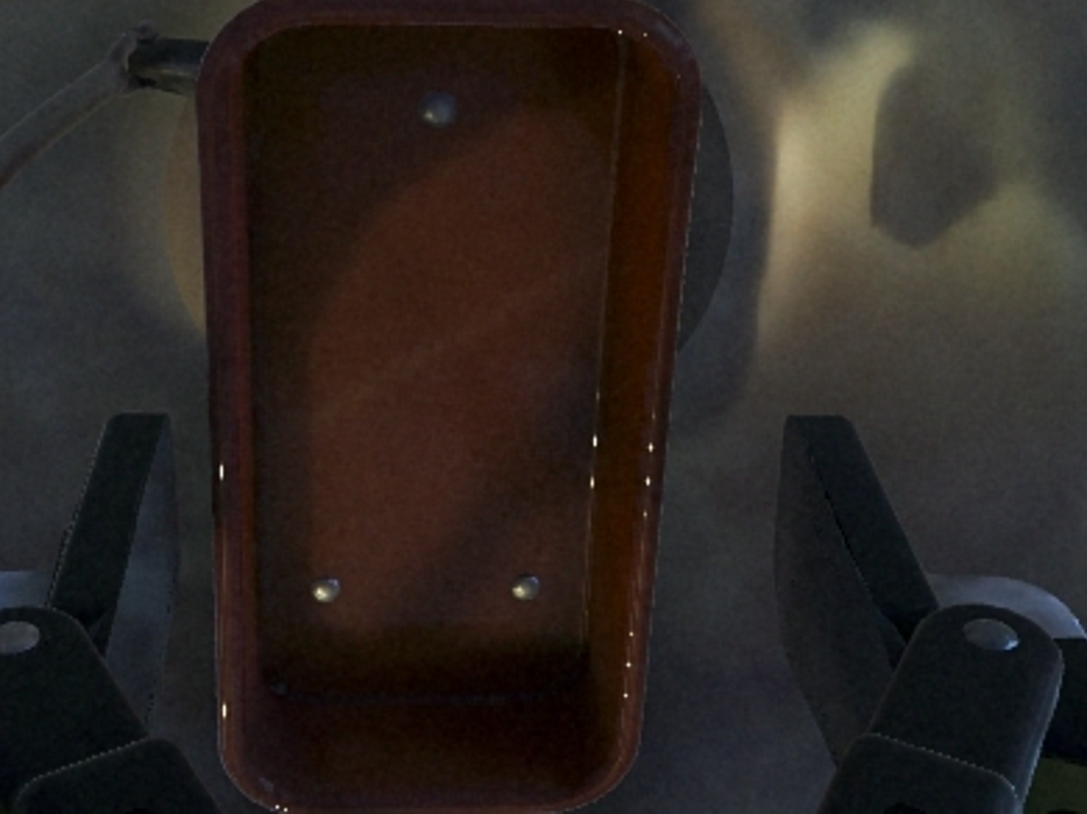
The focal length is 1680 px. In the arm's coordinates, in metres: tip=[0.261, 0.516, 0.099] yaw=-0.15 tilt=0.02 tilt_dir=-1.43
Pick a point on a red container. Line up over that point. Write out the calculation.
Red container: at (486, 425)
Spot straight below the gripper: (472, 428)
Gap right in the image ≈ 0.002 m
Gap up in the image ≈ 0.000 m
Image right, in the arm's axes = (cos(yaw), sin(yaw)) = (cos(-0.15), sin(-0.15)) = (0.989, -0.149)
Image up, in the arm's axes = (-sin(yaw), cos(yaw)) = (0.149, 0.989)
Move = gap right × image right + gap up × image up = 0.002 × (0.989, -0.149) + 0.000 × (0.149, 0.989) = (0.002, 0.000) m
Target = tip + move = (0.261, 0.516) + (0.002, 0.000) = (0.263, 0.516) m
Length of the move = √(0.002² + 0.000²) = 0.002 m
Lined up to begin with (within 0.02 m)? 0.002 < 0.02, so yes
